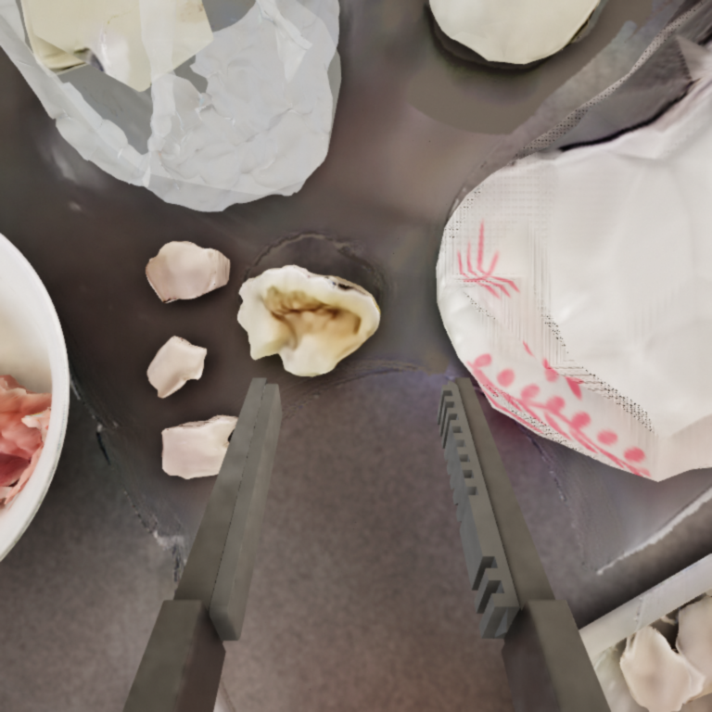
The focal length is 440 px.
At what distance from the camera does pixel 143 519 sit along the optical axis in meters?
0.222

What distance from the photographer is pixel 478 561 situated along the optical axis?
3.00 inches

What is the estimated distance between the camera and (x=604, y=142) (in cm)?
14.0

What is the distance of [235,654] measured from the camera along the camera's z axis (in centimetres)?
21.3

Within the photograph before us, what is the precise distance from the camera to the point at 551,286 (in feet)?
0.404

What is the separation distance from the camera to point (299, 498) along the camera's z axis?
21.7cm

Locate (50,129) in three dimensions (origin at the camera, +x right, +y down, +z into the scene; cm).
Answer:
(-17.2, -12.7, 24.6)

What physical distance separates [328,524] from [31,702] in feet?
0.573

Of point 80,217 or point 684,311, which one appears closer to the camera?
point 684,311

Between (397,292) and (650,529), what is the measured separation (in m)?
0.163

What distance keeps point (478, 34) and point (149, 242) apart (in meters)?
0.197

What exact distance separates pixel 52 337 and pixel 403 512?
171 millimetres

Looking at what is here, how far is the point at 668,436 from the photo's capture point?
0.419ft

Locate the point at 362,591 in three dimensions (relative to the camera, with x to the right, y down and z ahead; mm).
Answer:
(3, 114, 211)

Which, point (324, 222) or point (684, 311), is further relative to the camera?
point (324, 222)

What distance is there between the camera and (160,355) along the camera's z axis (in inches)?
8.35

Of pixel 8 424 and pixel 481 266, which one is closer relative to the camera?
pixel 481 266
